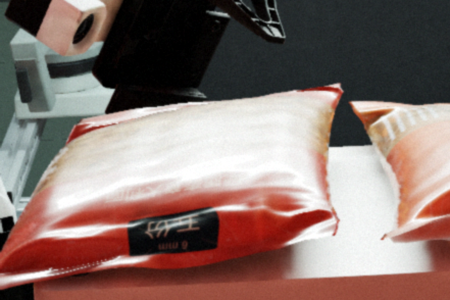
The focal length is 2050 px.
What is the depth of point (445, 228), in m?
0.900
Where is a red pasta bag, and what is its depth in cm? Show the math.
Position in the image: (143, 167)
Edge pixels: (26, 205), (328, 167)
Apparent span = √((328 − 26)² + (205 − 167)²) = 304 px
Physical span ≈ 14.2 cm
Distance from the camera = focal length × physical span / apparent span = 2050 × 14.2 / 304 = 95.8 cm
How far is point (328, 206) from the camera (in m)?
0.914
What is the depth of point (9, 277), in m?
0.909
